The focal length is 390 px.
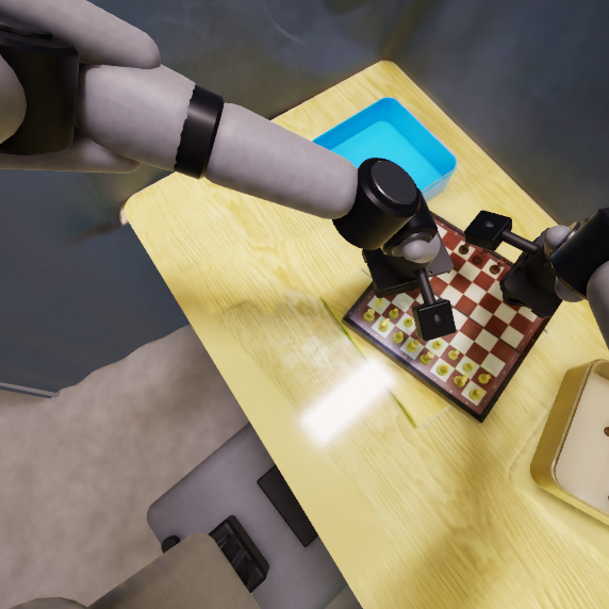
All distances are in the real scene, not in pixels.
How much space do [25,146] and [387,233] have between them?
0.879 feet

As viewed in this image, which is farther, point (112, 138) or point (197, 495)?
point (197, 495)

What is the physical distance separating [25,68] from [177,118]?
8.6 cm

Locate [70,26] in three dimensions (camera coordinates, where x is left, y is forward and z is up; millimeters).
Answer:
(135, 234, 161)

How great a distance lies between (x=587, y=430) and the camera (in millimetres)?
539

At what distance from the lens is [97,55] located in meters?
0.251

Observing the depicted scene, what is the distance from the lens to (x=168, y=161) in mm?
293

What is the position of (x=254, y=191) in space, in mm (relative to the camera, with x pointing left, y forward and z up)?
(39, 319, 90)

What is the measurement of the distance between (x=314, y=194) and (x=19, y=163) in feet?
0.677

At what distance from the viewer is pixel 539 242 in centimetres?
49.7

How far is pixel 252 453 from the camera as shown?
3.421ft

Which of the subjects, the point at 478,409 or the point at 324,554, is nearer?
the point at 478,409

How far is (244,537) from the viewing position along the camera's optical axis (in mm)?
929

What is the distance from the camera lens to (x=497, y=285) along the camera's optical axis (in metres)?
0.598

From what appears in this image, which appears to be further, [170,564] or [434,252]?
[434,252]

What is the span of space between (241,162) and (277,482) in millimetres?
912

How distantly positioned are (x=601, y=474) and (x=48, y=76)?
710mm

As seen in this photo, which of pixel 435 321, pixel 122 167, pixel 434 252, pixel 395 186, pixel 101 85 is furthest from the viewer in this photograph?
pixel 435 321

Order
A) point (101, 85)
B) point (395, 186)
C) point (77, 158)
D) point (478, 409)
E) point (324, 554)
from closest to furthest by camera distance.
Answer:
1. point (101, 85)
2. point (77, 158)
3. point (395, 186)
4. point (478, 409)
5. point (324, 554)

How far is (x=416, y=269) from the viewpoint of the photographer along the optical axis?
0.474 meters

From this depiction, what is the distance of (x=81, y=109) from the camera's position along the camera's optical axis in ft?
0.867

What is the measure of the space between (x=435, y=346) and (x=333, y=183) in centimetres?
33.0

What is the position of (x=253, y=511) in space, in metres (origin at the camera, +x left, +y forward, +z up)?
(0.129, 0.993, -0.532)
